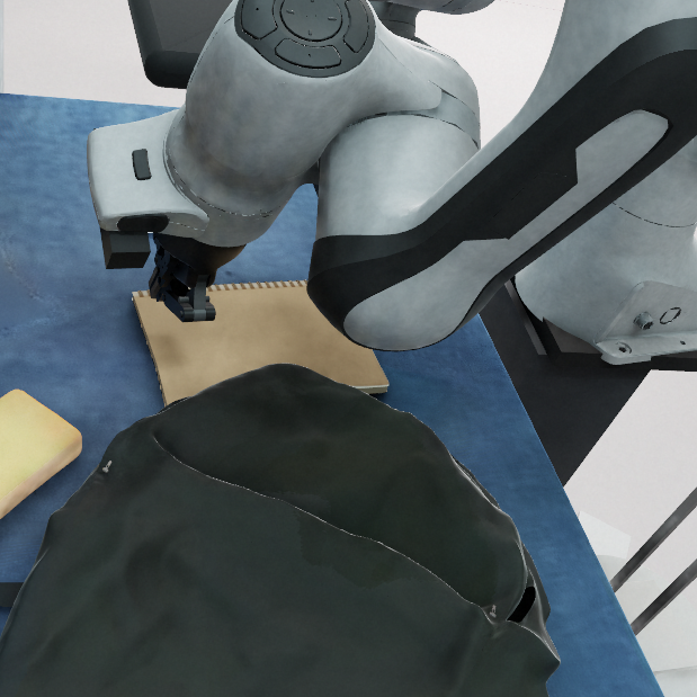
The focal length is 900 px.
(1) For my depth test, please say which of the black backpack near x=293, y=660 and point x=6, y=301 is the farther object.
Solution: point x=6, y=301
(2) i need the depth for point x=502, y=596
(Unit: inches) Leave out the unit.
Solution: 24.5
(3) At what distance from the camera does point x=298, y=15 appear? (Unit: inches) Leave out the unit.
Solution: 17.9
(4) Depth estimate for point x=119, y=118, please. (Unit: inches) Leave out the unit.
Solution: 39.8
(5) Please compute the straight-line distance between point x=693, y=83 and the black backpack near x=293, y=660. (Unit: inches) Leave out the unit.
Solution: 15.4
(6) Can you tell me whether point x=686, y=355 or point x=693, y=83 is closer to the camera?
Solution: point x=693, y=83
